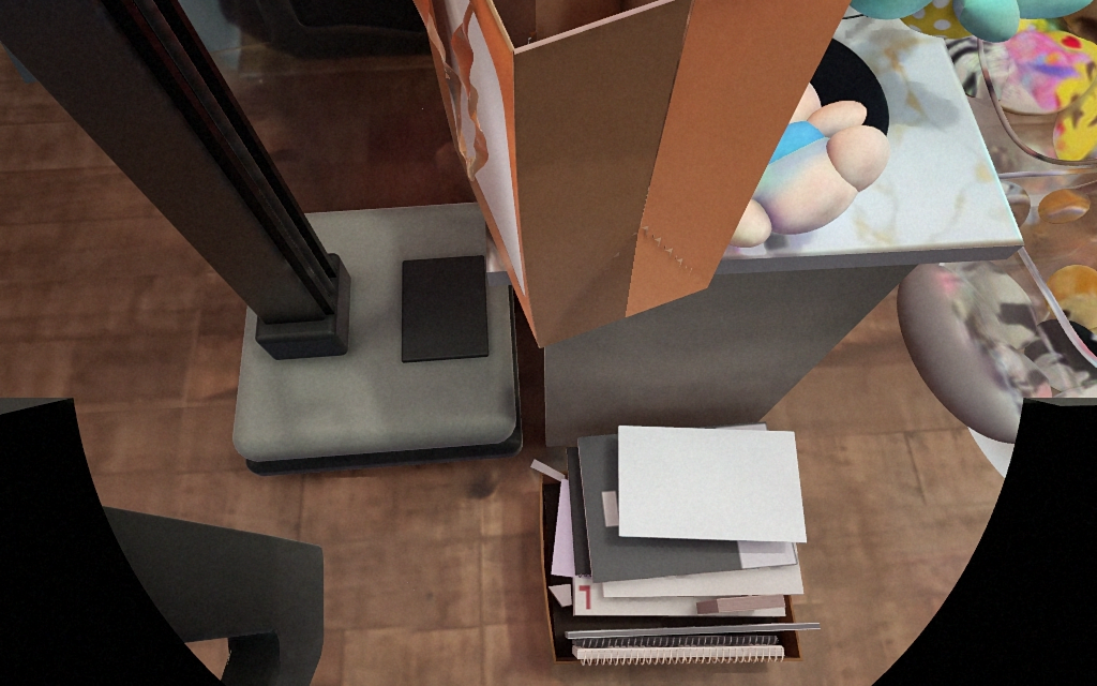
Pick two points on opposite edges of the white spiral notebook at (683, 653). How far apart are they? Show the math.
True size ≈ 27.8 cm
Opposite edges: (574, 655), (783, 653)
Size in pixels = √((783 - 574)² + (655 - 653)²) = 209 px
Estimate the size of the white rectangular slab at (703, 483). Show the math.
True size ≈ 26.3 cm
Opposite edges: (618, 481), (800, 487)
Size in pixels = √((800 - 618)² + (487 - 481)²) = 182 px
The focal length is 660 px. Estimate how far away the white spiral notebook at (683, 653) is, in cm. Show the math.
Distance = focal length · true size / size in pixels = 660 · 27.8 / 209 = 87.8 cm
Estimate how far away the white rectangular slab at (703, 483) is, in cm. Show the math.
Distance = focal length · true size / size in pixels = 660 · 26.3 / 182 = 95.4 cm
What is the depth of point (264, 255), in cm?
88.0
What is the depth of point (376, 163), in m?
1.538
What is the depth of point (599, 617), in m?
1.083
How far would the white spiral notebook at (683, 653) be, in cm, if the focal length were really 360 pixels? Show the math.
Distance = focal length · true size / size in pixels = 360 · 27.8 / 209 = 47.9 cm
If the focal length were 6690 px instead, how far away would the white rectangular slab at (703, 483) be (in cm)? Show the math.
Distance = focal length · true size / size in pixels = 6690 · 26.3 / 182 = 966.7 cm
